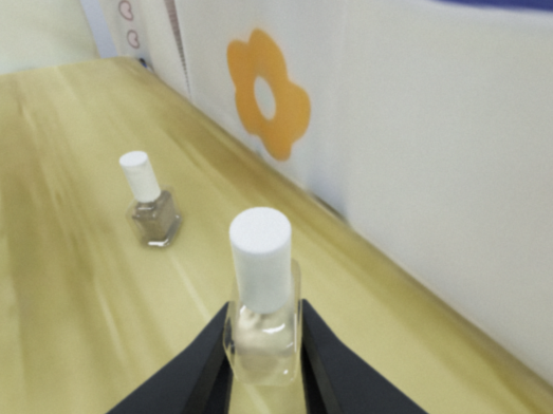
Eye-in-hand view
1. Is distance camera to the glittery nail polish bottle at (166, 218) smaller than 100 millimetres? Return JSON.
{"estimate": false}
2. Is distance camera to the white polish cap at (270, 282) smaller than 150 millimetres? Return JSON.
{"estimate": true}
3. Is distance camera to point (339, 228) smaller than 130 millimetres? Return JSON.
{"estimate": false}
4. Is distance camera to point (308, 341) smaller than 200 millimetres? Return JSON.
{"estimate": true}
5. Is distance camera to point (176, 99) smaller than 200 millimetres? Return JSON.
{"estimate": false}
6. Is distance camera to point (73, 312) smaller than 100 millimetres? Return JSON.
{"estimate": false}
